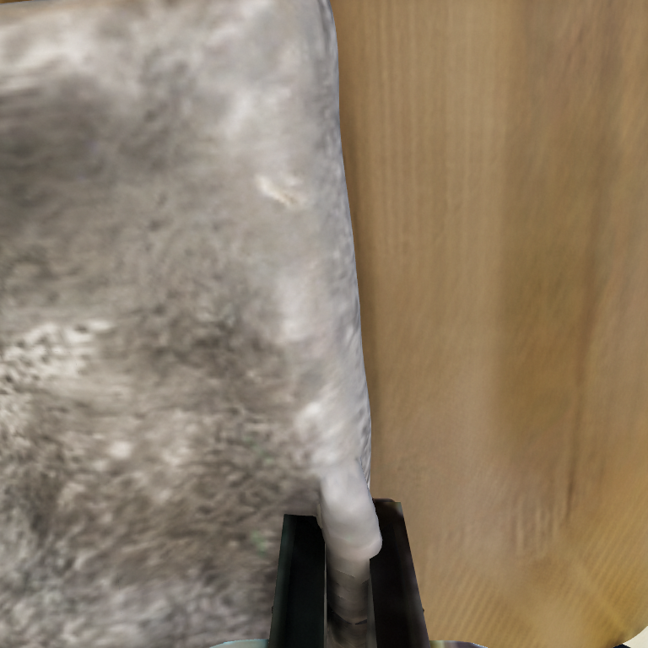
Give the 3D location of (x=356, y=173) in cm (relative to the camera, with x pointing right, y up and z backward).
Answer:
(0.7, 3.3, -13.1)

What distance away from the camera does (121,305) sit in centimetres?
8.5

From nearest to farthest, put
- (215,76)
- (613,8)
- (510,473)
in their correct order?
1. (215,76)
2. (613,8)
3. (510,473)

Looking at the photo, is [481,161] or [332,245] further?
[481,161]

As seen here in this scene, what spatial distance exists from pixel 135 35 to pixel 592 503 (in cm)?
19.6

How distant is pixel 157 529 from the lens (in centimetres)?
10.4

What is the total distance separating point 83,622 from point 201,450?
0.037m

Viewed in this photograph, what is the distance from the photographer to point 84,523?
0.102 m

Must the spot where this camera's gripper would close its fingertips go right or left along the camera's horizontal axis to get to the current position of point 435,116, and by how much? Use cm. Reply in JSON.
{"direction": "right", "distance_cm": 2.1}

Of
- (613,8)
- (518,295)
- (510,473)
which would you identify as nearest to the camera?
(613,8)

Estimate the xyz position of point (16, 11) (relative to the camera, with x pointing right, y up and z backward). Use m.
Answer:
(-0.034, 0.035, -0.067)

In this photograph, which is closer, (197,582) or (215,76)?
(215,76)

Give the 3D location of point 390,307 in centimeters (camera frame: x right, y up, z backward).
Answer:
(1.6, 0.4, -14.7)

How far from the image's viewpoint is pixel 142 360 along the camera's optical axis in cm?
8.9

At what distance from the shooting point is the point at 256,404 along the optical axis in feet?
0.309

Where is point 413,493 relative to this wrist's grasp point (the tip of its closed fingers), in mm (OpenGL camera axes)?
(22, -9, -63)

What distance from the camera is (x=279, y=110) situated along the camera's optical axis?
0.244 ft

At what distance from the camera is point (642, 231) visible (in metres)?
0.161

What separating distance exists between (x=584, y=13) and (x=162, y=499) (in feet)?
0.436

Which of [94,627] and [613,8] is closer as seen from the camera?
[94,627]

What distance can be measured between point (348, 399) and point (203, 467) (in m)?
0.027

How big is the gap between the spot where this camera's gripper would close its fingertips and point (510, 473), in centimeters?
8.9

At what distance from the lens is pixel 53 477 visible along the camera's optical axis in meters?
0.101

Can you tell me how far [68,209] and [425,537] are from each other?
0.146 m

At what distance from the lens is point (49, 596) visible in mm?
103

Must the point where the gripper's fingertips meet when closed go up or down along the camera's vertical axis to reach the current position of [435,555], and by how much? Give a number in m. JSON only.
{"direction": "down", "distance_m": 0.032}
